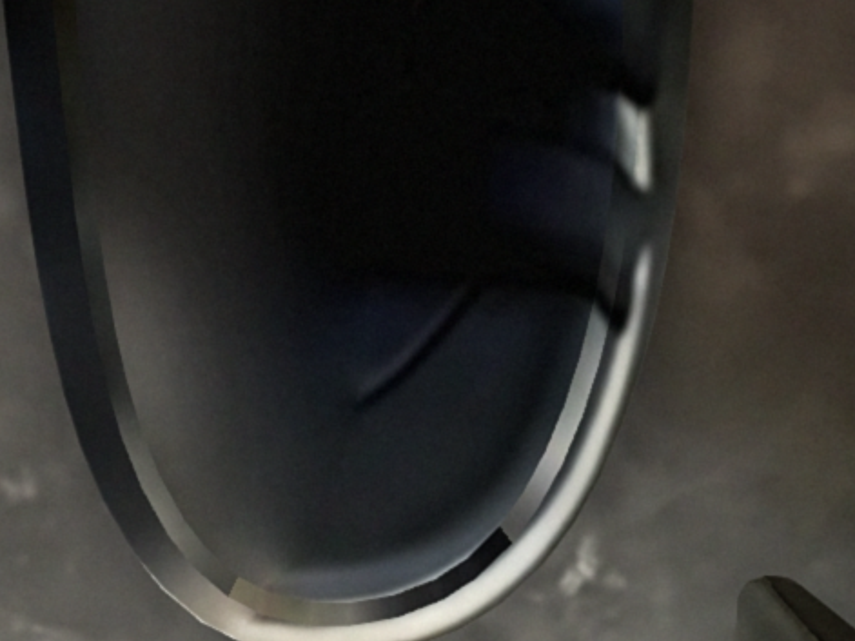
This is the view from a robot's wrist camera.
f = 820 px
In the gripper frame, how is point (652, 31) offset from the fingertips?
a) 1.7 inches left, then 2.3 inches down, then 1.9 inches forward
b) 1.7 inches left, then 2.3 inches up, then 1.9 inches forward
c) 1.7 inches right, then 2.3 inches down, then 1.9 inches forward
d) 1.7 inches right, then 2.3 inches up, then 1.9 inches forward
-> d) 1.7 inches right, then 2.3 inches up, then 1.9 inches forward
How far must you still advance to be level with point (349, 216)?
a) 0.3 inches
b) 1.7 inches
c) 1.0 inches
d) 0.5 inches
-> b) 1.7 inches
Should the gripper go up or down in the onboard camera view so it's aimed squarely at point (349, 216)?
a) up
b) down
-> a) up
